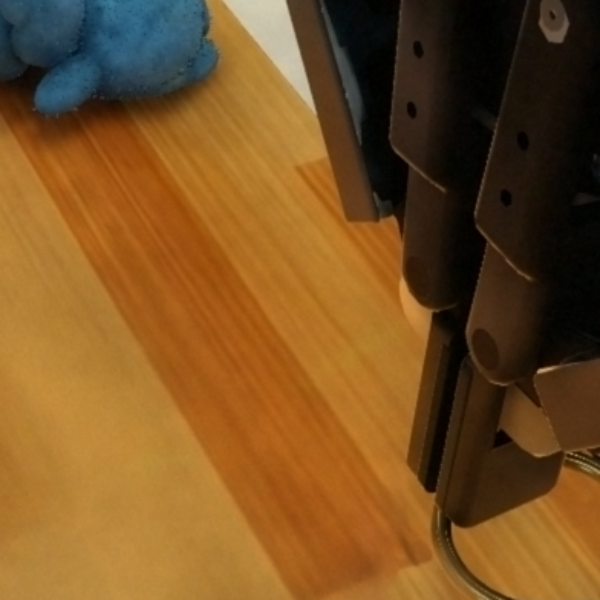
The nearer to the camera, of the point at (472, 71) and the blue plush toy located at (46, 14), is the point at (472, 71).
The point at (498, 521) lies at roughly 29.6 cm from the camera.
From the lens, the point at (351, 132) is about 21.6 cm away.
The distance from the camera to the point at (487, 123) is 19.2 cm.
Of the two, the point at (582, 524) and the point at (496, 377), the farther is the point at (582, 524).
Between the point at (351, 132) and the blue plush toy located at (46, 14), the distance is 16.8 cm.
